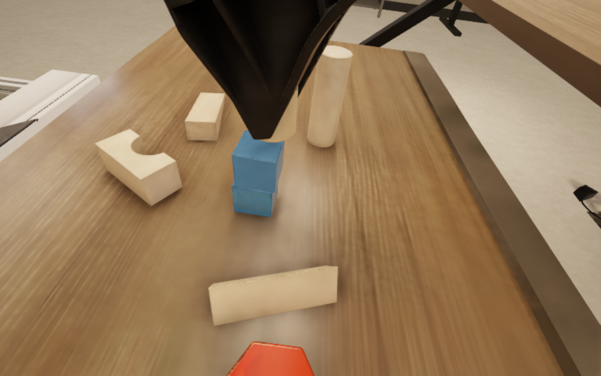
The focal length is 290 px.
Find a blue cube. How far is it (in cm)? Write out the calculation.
Position in the image: (250, 201)
Edges: (232, 198), (275, 201)
Size in the image = √((275 - 232)² + (201 - 198)²) = 43 px
Physical size ≈ 3.2 cm
Distance from the camera = focal length · physical size / size in the image = 290 · 3.2 / 43 = 21.6 cm
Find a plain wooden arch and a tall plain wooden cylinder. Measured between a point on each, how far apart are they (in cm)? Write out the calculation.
Plain wooden arch: pixel (154, 171), depth ≈ 21.1 cm
Tall plain wooden cylinder: pixel (336, 63), depth ≈ 23.9 cm
Gap across the image ≈ 16.4 cm
Depth gap = 23.9 - 21.1 = 2.8 cm
Straight-line distance = √(gap across the image² + depth gap²) = √(16.4² + 2.8²) = 16.6 cm
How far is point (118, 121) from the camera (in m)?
0.296
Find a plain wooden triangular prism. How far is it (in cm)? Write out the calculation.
Position in the image: (269, 297)
Edges: (210, 305), (337, 284)
Size in the image = √((337 - 210)² + (305 - 284)²) = 129 px
Physical size ≈ 7.6 cm
Distance from the camera = focal length · physical size / size in the image = 290 · 7.6 / 129 = 17.1 cm
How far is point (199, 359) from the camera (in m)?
0.155
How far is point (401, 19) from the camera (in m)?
0.508
